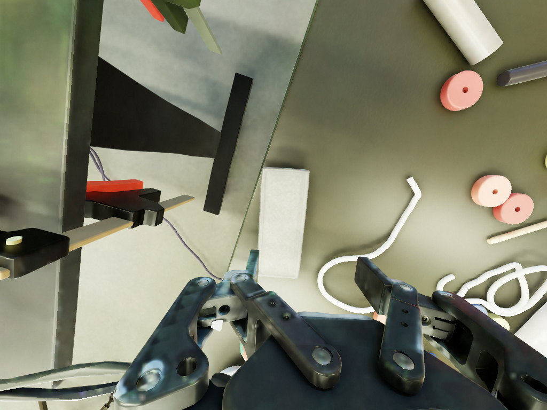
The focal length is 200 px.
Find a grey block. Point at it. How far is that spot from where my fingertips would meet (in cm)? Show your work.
Where the fingertips would meet: at (305, 260), depth ≈ 16.6 cm
Grey block: at (278, 200), depth ≈ 22.0 cm
Forward = object depth - fingertip depth = 22.0 - 16.6 = 5.4 cm
Right of the fingertips ≈ -2.1 cm
Down from the fingertips ≈ -4.9 cm
Total distance = √(forward² + right² + down²) = √(5.4² + (-2.1)² + (-4.9)²) = 7.6 cm
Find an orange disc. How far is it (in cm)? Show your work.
Pixel: (489, 189)
Edges: (491, 175), (491, 207)
Size in the image = 207 - 175 = 32 px
Physical size ≈ 3.7 cm
Depth = focal length × physical size / size in the image = 200 × 3.7 / 32 = 23.1 cm
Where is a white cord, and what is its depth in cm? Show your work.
Pixel: (523, 304)
Edges: (497, 268), (514, 315)
Size in the image = √((514 - 497)² + (315 - 268)²) = 50 px
Physical size ≈ 6.8 cm
Depth = focal length × physical size / size in the image = 200 × 6.8 / 50 = 27.2 cm
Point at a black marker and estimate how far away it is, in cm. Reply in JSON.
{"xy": [526, 75], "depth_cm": 20.6}
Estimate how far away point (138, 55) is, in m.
0.87
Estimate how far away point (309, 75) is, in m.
0.22
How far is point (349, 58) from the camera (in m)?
0.22
